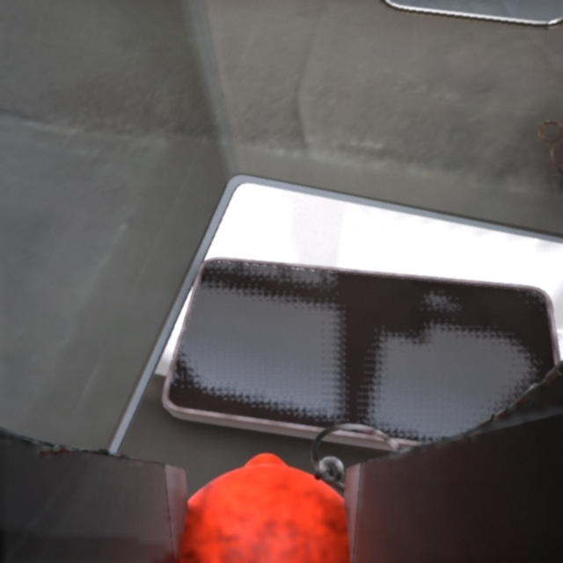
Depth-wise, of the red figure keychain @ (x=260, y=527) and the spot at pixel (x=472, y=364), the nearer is the red figure keychain @ (x=260, y=527).
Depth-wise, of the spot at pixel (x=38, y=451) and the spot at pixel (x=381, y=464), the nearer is the spot at pixel (x=38, y=451).
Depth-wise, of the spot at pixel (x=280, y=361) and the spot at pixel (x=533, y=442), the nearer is the spot at pixel (x=533, y=442).
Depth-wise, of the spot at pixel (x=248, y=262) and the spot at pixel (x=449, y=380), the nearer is the spot at pixel (x=449, y=380).
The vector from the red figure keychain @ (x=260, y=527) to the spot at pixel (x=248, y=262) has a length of 12 cm.
